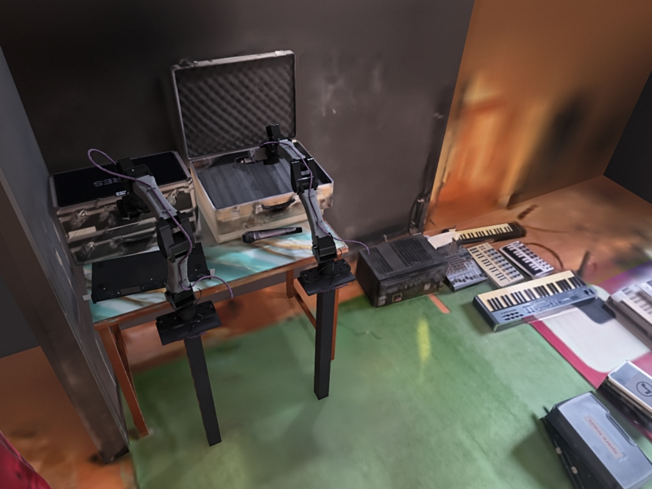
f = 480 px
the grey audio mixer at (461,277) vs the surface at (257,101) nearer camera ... the surface at (257,101)
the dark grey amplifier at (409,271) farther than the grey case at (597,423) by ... 0.55 metres
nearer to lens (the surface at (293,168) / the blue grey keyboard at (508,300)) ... the surface at (293,168)
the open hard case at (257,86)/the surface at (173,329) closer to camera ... the surface at (173,329)
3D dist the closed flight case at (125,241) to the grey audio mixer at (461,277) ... 1.99 metres
